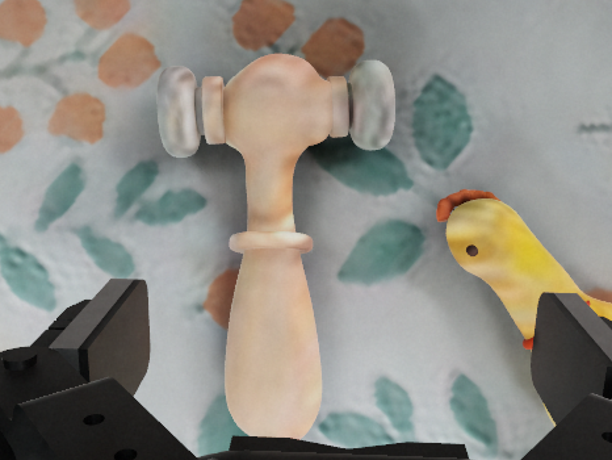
the light orange toy hammer near (x=262, y=360) camera depth	20.5 centimetres
3D dist point (x=258, y=256) to the light orange toy hammer near (x=262, y=360)	3.3 centimetres
depth at point (x=254, y=25)	25.5 centimetres
depth at point (x=62, y=421)	8.1 centimetres
distance from point (x=62, y=421) to point (x=430, y=264)	17.4 centimetres
